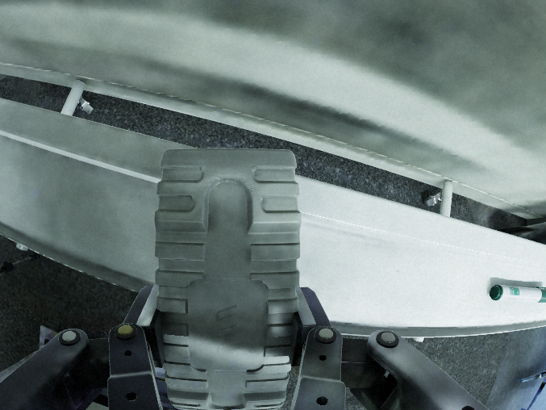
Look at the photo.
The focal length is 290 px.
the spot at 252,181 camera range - 10.8 centimetres
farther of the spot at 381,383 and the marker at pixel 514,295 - The marker at pixel 514,295
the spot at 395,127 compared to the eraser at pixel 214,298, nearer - The eraser at pixel 214,298
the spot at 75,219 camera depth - 17.7 centimetres
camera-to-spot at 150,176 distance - 16.8 centimetres
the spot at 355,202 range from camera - 19.2 centimetres
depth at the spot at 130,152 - 16.4 centimetres
